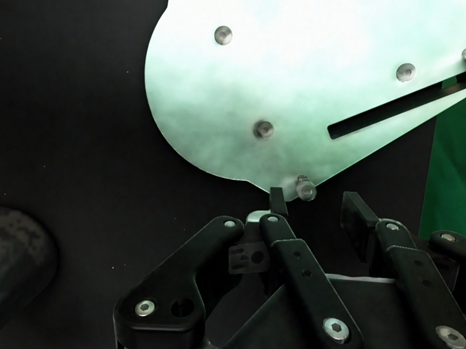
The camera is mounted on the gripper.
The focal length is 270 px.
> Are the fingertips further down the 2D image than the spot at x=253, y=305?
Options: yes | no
no
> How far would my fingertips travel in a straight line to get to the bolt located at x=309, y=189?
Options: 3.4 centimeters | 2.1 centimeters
2.1 centimeters
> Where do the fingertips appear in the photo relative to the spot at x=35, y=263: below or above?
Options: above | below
above
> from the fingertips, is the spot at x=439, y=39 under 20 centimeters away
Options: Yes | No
Yes
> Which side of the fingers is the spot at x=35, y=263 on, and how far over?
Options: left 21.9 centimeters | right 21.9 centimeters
left 21.9 centimeters
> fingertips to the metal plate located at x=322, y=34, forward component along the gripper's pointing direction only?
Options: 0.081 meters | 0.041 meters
0.041 meters
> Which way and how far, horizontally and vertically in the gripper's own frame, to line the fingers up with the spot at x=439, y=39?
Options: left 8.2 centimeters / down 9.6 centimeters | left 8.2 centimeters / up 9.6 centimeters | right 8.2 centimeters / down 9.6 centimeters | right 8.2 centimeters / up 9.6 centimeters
right 8.2 centimeters / up 9.6 centimeters
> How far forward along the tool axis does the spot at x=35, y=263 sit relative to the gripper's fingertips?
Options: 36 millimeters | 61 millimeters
36 millimeters
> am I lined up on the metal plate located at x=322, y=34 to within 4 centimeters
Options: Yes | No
No
